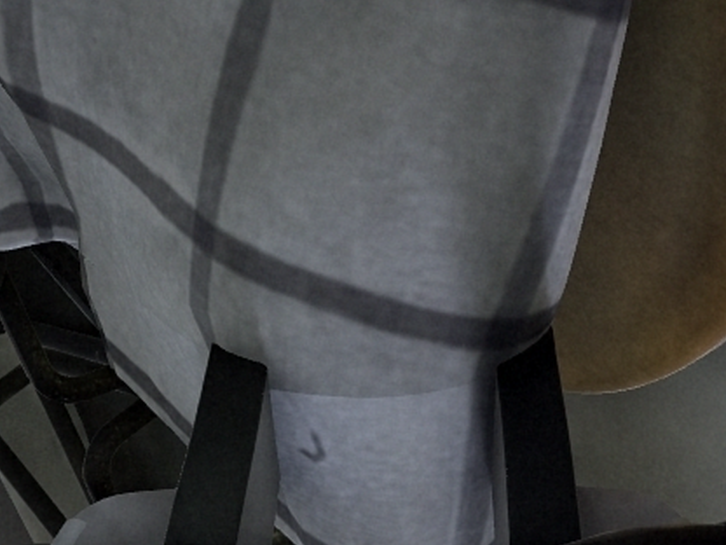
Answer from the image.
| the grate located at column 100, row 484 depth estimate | 385 mm |
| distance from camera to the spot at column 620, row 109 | 161 mm |
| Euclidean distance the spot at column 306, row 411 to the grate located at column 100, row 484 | 248 mm |
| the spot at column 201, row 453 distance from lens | 138 mm |
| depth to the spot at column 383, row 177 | 134 mm |
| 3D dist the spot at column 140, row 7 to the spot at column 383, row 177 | 35 mm |
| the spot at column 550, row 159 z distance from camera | 134 mm |
